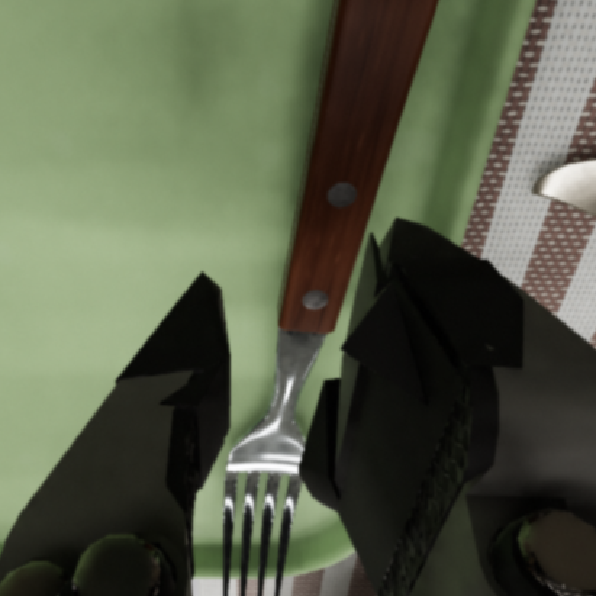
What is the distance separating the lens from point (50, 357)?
0.147 metres

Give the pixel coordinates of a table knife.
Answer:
[585,186]

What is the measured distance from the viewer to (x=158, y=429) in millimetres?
75

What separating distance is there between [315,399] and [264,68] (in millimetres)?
91

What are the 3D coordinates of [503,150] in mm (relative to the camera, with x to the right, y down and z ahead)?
(41, -30, 122)

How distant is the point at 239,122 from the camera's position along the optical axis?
0.357 ft

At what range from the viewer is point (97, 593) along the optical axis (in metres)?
0.054

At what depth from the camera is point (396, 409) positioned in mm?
80

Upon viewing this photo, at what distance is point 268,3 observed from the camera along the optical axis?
9.5 centimetres

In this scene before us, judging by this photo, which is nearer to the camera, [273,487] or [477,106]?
[477,106]

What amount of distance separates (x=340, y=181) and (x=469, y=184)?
0.075 ft

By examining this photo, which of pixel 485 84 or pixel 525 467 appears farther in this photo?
pixel 485 84

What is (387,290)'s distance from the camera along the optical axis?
73 mm

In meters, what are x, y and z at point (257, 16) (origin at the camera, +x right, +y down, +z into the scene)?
(-0.007, -0.046, 0.097)

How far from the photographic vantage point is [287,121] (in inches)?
4.31

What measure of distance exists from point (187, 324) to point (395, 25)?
0.180 feet

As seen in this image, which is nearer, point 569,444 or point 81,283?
point 569,444
